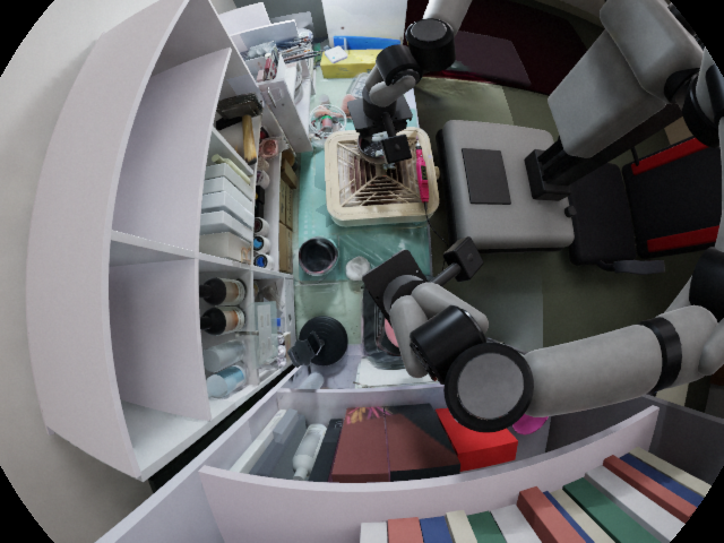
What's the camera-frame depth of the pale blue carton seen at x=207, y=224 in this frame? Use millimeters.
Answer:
308 mm
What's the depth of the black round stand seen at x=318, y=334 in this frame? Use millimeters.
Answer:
606 mm
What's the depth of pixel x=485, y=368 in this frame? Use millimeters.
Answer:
169 mm
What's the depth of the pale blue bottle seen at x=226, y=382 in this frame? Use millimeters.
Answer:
322 mm
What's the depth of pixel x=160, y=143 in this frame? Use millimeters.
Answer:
267 mm
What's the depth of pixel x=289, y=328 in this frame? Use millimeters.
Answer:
574 mm
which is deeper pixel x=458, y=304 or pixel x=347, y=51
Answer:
Pixel x=347, y=51
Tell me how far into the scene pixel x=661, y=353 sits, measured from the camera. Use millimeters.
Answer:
120 mm
